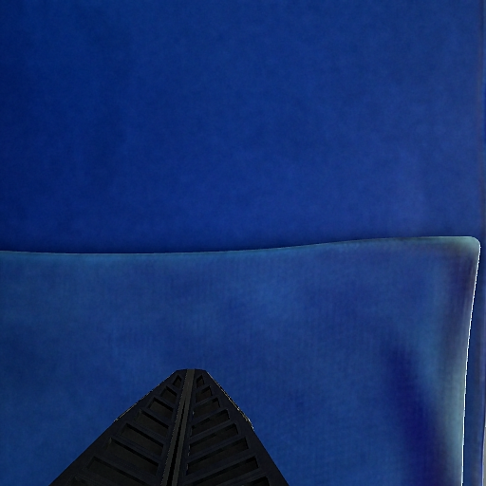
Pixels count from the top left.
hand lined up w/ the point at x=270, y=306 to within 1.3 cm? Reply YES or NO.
NO
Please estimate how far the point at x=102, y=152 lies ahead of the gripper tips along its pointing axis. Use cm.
7.4 cm
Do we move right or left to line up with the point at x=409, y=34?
right
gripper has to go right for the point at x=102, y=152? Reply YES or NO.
NO
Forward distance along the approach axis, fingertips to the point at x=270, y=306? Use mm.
46 mm
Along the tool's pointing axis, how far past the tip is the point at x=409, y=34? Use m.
0.093 m
